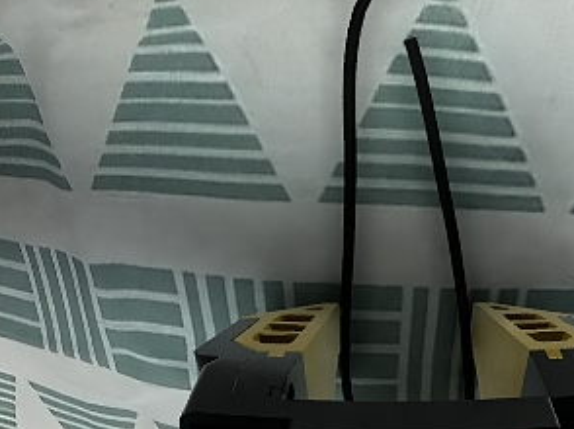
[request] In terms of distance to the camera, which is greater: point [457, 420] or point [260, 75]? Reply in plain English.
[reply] Point [260, 75] is deeper.
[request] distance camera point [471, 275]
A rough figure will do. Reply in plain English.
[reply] The depth is 16 centimeters.
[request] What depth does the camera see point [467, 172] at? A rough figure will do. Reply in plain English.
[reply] I'd estimate 14 centimeters.
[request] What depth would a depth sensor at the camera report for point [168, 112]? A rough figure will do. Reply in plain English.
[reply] Roughly 16 centimeters from the viewpoint.
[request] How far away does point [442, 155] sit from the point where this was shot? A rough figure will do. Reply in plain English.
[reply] Estimated at 14 centimeters.
